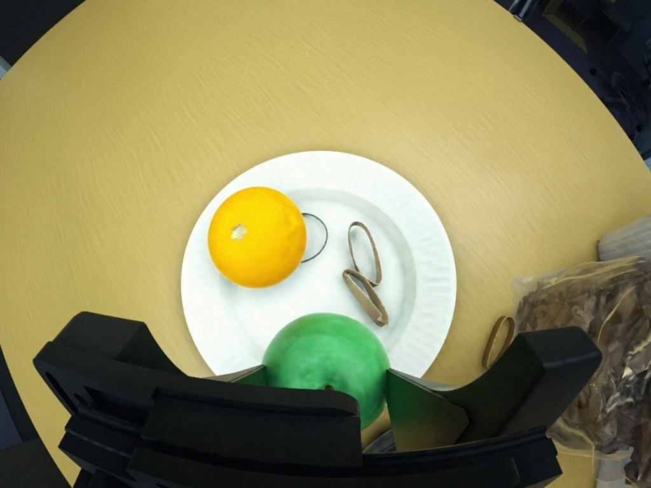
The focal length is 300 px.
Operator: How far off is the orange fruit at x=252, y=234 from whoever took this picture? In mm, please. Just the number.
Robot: 194
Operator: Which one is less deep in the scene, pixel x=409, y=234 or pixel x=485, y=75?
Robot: pixel x=409, y=234
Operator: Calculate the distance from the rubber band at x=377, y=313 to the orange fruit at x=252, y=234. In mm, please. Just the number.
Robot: 114
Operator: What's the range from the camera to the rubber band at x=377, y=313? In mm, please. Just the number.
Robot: 233
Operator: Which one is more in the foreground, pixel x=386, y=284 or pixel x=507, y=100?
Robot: pixel x=386, y=284
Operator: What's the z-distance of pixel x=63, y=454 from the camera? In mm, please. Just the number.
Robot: 205
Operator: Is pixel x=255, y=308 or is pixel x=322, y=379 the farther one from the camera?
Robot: pixel x=255, y=308
